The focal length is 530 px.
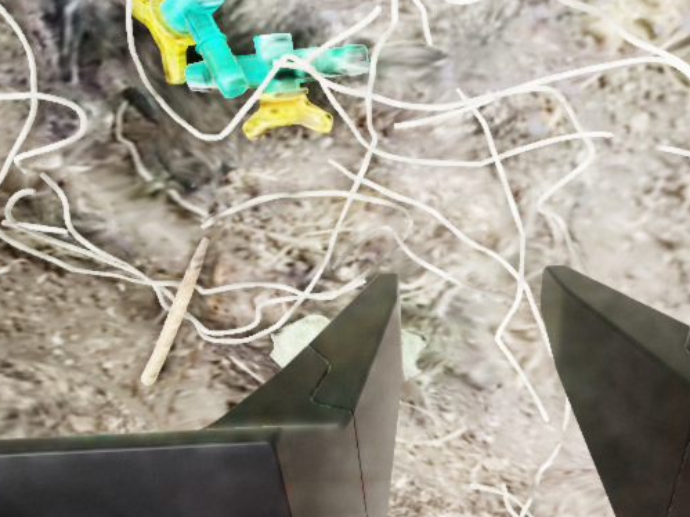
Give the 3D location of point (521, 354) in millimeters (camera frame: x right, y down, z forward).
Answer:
(114, 62, 328)

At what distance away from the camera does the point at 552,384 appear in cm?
32.8

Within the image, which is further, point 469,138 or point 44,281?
point 44,281

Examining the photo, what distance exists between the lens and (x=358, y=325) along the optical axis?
83 millimetres

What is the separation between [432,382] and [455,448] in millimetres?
58

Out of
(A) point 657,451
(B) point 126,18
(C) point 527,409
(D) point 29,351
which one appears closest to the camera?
(A) point 657,451

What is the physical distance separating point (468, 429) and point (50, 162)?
312 mm

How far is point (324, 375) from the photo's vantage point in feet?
0.226

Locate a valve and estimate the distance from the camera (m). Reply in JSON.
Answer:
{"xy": [194, 8], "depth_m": 0.282}

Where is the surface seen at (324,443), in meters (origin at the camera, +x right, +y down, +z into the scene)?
(-0.002, 0.017, 0.049)

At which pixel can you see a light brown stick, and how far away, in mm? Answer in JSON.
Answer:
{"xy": [147, 376], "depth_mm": 367}

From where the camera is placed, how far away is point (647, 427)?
6.7 centimetres

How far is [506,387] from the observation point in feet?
1.109

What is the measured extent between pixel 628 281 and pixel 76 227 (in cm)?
33.6

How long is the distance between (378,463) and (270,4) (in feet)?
0.943

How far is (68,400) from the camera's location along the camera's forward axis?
0.373m

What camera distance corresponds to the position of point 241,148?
33.0cm

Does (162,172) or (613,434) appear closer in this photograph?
(613,434)

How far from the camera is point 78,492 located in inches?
1.58
